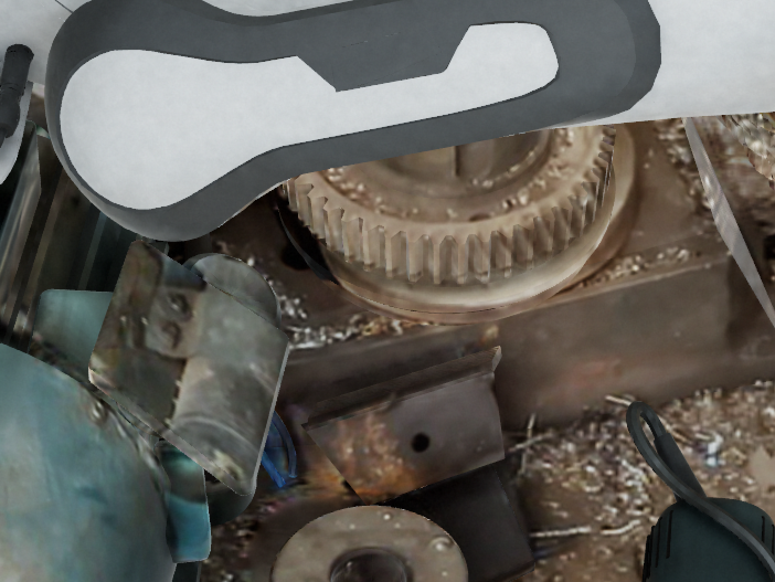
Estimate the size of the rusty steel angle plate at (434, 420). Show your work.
Real size: about 8.5 cm
Opposite edges: (329, 458), (497, 405)
Apparent size = sqrt((497 - 329)^2 + (458 - 405)^2) = 176 px
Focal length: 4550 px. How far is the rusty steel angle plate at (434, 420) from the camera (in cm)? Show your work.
Distance from the camera = focal length * real size / apparent size = 4550 * 8.5 / 176 = 219.7 cm
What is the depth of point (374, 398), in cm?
212.1
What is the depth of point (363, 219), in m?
2.100
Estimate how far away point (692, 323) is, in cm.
222.2
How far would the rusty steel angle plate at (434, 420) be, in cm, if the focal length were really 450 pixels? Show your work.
Distance from the camera = focal length * real size / apparent size = 450 * 8.5 / 176 = 21.7 cm
